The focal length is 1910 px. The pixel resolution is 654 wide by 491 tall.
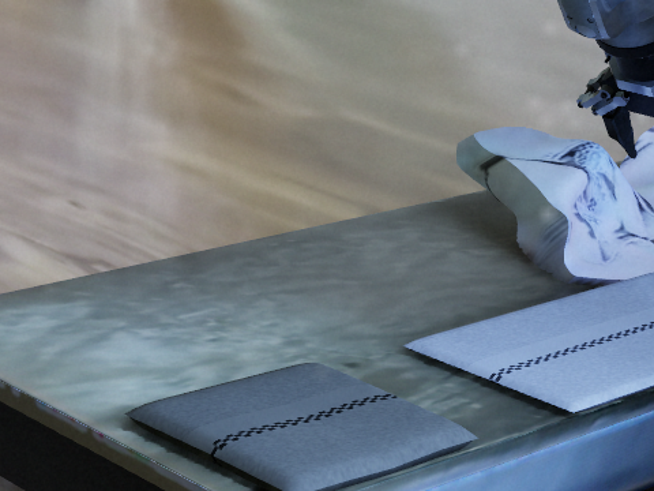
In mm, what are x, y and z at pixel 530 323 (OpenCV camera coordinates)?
(139, 53, 1302)

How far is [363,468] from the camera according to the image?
3.469ft

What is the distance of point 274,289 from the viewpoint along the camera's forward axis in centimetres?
138.5

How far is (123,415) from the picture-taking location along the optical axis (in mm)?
1144

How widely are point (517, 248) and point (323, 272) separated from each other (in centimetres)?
17.0

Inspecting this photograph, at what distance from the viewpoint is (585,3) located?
1.341 meters

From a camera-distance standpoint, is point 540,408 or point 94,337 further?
point 94,337

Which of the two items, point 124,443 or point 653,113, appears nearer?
point 124,443

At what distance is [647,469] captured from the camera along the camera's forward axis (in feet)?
4.060

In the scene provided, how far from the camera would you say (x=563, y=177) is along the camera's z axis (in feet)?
4.784

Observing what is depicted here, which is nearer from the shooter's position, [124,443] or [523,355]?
[124,443]

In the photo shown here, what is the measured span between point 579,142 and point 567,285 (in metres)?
0.141

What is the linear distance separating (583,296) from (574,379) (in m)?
0.171

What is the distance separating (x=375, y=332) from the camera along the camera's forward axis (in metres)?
1.304

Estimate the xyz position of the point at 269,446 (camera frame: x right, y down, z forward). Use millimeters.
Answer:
(-32, 112, 1067)

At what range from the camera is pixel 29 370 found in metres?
1.211

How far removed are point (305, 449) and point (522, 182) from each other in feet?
1.548
